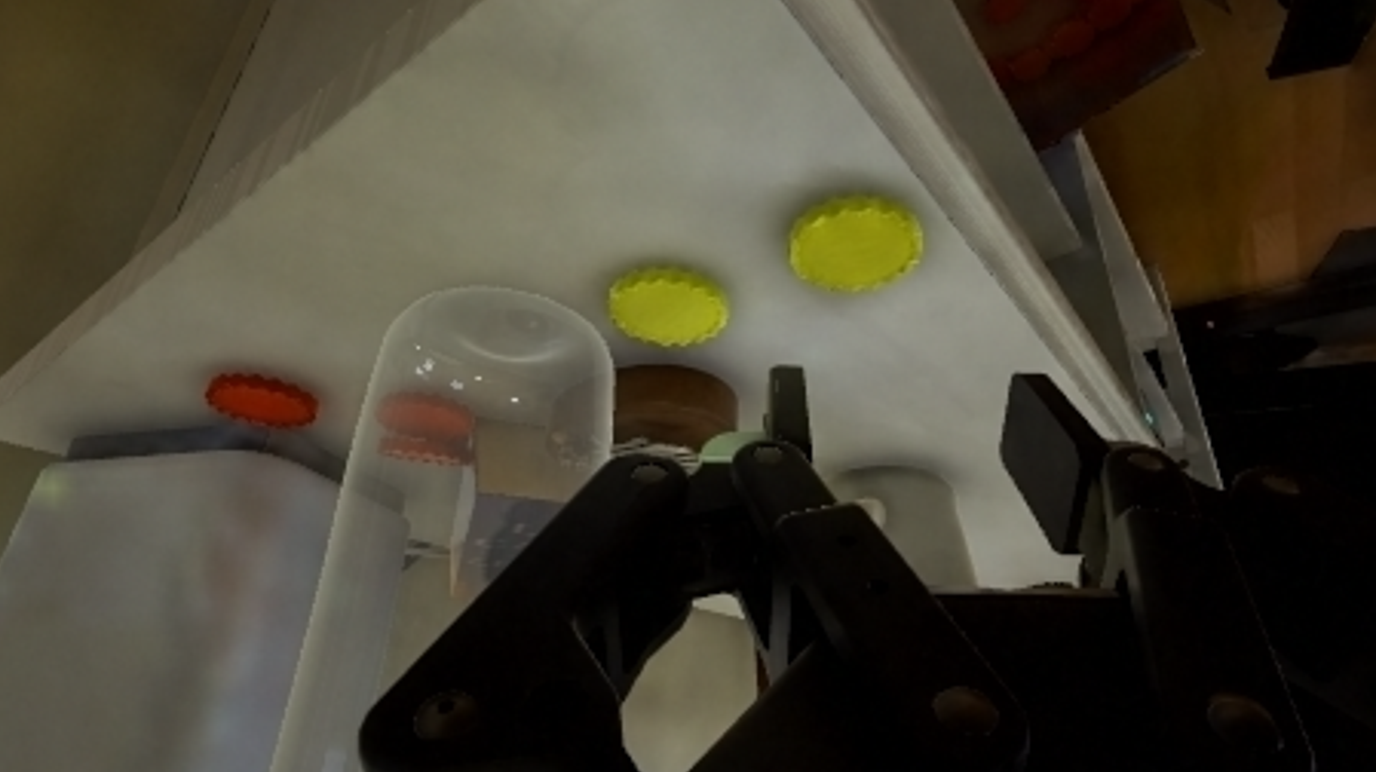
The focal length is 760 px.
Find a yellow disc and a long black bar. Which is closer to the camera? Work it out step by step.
Yellow disc: at (865, 237), depth ≈ 17.9 cm
Long black bar: at (1282, 307), depth ≈ 128.8 cm
Depths: 17.9 < 128.8
Closer to the camera: yellow disc
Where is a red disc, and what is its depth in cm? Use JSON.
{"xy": [240, 387], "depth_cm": 24.3}
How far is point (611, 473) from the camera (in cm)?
11.3
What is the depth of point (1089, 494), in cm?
13.0
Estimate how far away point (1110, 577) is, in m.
0.105
